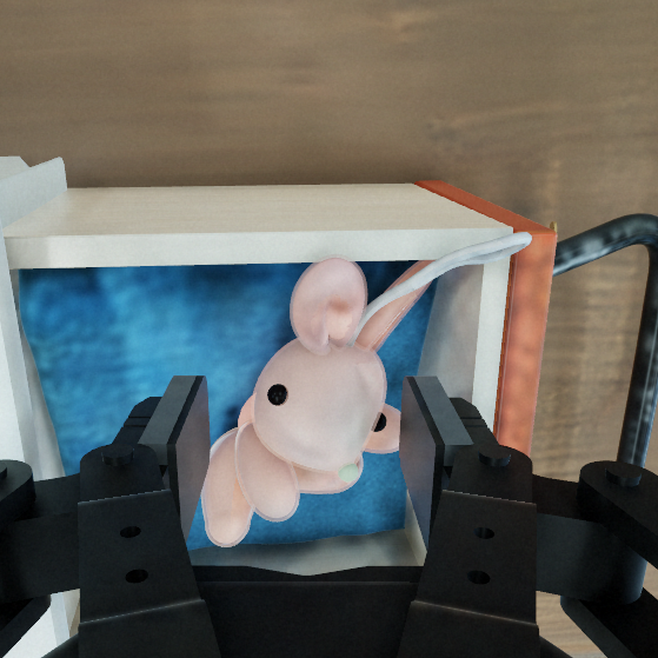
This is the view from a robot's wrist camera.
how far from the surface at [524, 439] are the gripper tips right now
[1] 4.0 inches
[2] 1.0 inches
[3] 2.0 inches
3
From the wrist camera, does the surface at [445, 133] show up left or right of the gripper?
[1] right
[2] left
1
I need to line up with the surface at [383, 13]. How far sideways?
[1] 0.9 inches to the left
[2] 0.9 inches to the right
2
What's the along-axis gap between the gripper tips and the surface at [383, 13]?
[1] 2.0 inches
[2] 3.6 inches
2
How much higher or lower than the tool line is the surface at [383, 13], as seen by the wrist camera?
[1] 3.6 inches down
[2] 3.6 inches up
2
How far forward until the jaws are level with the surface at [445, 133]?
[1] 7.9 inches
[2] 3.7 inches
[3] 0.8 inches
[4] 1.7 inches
2
